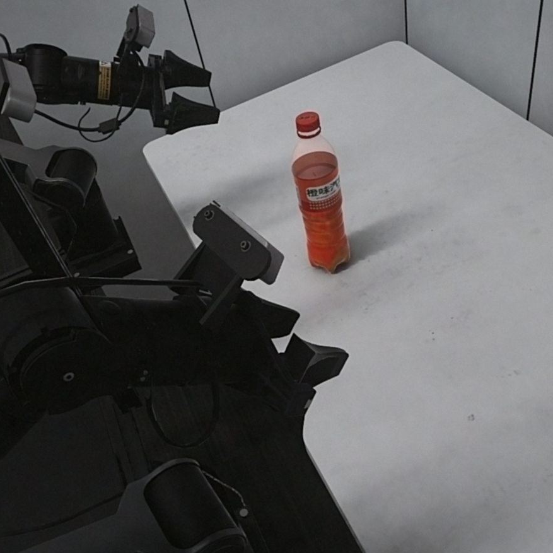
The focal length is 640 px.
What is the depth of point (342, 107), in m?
1.261
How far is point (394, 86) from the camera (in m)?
1.268
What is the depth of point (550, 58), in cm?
100.7
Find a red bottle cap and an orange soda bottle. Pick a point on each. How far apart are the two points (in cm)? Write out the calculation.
Red bottle cap: at (312, 123), depth ≈ 79.8 cm
Orange soda bottle: at (326, 211), depth ≈ 87.8 cm
Offset in the image plane ≈ 9.9 cm
Depth offset = 87.8 − 79.8 = 8.0 cm
Straight-line distance = √(offset in the image plane² + depth offset²) = √(9.9² + 8.0²) = 12.7 cm
